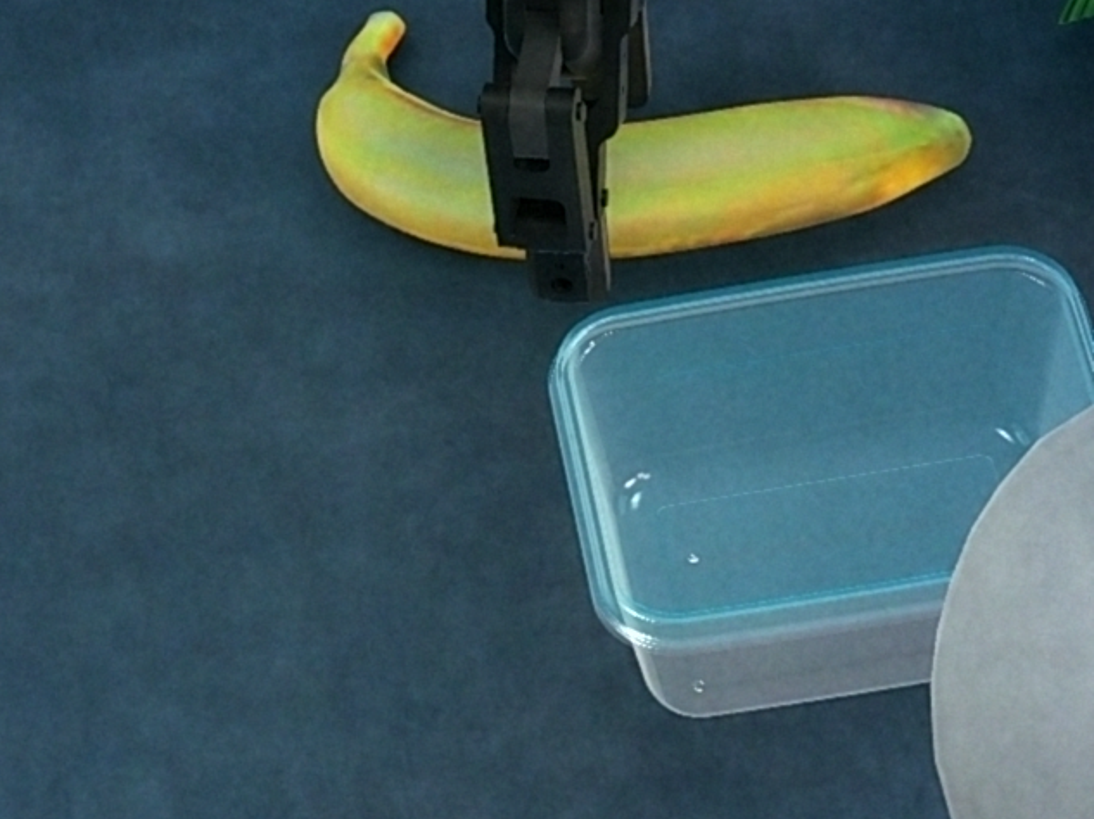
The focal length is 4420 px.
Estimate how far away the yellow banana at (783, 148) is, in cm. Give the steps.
Physical size: about 3.6 cm
Edges: (776, 102), (795, 229)
Apparent size = sqrt((795 - 776)^2 + (229 - 102)^2) = 128 px
Depth = focal length * physical size / apparent size = 4420 * 3.6 / 128 = 124.3 cm
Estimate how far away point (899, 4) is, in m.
1.30
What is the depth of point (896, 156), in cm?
123.1
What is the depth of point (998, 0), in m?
1.30
